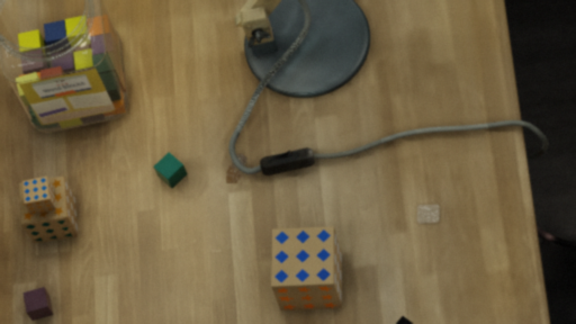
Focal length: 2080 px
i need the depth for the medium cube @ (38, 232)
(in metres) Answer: 2.37
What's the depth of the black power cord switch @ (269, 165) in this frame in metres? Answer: 2.37
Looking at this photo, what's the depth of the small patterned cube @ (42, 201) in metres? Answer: 2.33
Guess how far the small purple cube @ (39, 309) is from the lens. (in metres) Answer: 2.33
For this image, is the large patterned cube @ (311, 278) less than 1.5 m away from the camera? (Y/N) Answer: N
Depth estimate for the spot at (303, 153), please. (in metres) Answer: 2.38
